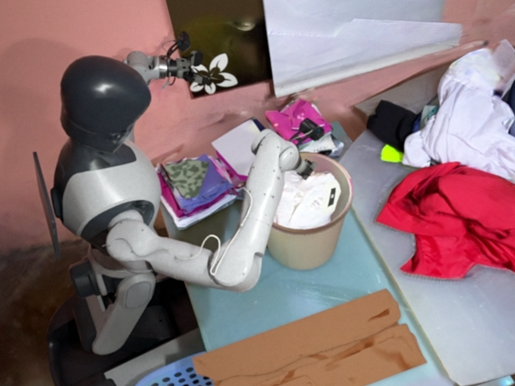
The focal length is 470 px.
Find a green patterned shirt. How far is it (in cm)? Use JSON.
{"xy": [177, 174], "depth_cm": 174.2}
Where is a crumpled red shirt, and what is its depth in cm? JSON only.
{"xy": [505, 224], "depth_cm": 132.5}
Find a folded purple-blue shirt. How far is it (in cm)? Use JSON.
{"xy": [212, 179], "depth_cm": 173.2}
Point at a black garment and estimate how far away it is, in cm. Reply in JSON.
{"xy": [385, 122], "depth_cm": 177.4}
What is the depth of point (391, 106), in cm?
178.3
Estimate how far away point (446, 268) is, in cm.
138.8
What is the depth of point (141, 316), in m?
2.133
